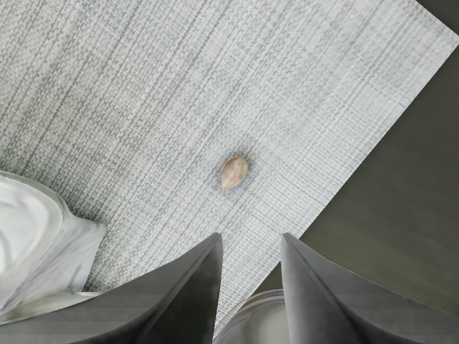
The gap from the gripper tips to the surface at (172, 224) is around 0.082 metres.
